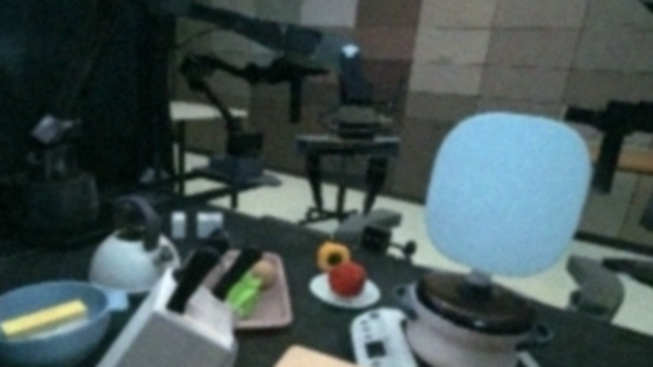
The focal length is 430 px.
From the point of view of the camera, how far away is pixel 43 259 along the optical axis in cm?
61.2

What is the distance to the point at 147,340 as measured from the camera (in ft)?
0.934

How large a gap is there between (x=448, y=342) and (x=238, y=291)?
250mm

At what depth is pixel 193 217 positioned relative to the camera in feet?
2.849

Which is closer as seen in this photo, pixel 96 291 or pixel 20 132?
pixel 96 291

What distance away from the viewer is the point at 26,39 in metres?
0.814

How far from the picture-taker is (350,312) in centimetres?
57.1

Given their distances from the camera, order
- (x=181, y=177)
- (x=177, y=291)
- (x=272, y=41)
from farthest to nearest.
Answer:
(x=181, y=177) > (x=272, y=41) > (x=177, y=291)

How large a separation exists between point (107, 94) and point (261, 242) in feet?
1.629

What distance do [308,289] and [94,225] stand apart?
39.0 centimetres

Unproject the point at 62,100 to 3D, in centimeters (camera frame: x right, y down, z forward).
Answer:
(-42.1, -12.9, 66.2)

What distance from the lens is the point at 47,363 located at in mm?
364

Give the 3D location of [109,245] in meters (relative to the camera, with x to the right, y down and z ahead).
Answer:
(-0.291, 0.083, 0.546)

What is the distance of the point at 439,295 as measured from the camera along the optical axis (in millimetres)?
420

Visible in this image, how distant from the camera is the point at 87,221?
0.712m

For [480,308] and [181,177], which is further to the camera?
[181,177]

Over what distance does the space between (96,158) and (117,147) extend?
5.6cm
